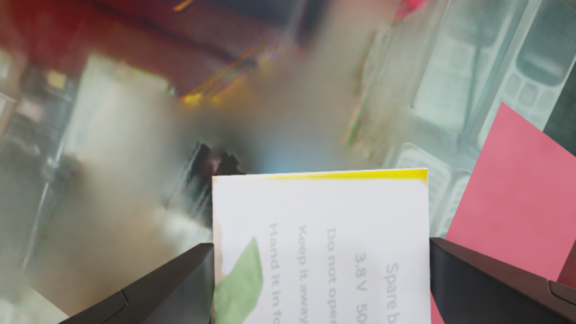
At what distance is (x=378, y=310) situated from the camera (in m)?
0.105

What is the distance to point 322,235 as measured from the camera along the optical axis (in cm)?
10.5

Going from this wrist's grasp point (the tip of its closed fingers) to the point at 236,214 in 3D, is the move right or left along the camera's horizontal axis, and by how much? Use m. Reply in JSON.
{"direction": "left", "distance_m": 0.022}

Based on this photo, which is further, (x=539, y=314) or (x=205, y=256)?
(x=205, y=256)

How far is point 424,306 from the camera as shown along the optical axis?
0.342ft

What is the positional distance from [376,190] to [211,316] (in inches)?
2.30

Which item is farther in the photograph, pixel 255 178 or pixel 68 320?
pixel 255 178

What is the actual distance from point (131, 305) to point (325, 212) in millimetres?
55

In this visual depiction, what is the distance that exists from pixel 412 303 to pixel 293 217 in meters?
0.040

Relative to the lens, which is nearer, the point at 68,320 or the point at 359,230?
the point at 68,320

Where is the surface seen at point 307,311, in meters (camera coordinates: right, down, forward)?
(0.005, 0.042, 0.105)

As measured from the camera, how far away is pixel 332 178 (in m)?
0.105

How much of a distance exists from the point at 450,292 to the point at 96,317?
7.8 cm

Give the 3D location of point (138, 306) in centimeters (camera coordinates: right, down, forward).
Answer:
(-2.7, 2.6, 6.8)

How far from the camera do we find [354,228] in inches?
4.14

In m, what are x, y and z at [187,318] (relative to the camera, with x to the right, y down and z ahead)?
(-0.022, 0.034, 0.083)

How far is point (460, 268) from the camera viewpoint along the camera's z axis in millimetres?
89

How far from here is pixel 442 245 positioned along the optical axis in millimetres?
100

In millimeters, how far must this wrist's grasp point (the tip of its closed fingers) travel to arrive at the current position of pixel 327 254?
7

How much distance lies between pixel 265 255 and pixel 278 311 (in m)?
0.016

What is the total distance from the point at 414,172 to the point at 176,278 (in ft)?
0.220

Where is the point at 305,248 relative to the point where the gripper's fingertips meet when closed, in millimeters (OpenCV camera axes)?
(-3, -4, -5)

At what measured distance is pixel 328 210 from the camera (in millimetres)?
105

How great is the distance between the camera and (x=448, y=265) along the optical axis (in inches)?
3.70
